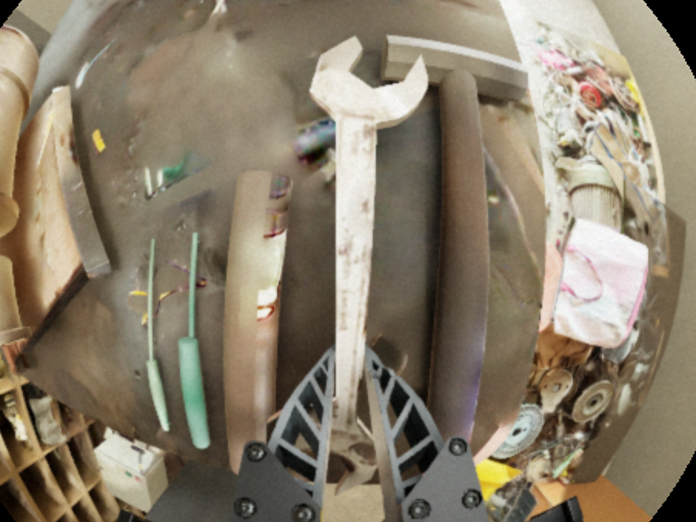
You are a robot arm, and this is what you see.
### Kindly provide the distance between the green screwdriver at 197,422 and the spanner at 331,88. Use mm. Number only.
227

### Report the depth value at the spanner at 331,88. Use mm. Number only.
116

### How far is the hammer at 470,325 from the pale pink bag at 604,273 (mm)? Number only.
977

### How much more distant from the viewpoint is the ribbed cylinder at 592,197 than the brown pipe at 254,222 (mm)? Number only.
639

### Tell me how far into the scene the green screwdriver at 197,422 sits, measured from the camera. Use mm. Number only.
159

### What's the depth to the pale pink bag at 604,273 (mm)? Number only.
684

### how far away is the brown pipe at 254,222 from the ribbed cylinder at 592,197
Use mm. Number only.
1202

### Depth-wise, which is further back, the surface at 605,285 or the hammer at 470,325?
surface at 605,285

